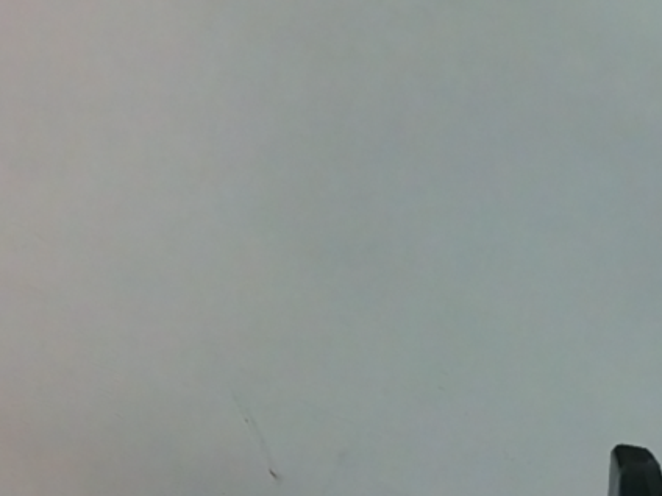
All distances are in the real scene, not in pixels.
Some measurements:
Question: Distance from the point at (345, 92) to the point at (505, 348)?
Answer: about 21.2 cm

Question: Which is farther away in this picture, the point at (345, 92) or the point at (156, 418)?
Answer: the point at (156, 418)

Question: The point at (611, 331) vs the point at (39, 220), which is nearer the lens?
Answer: the point at (611, 331)

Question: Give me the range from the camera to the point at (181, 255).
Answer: about 53.3 cm

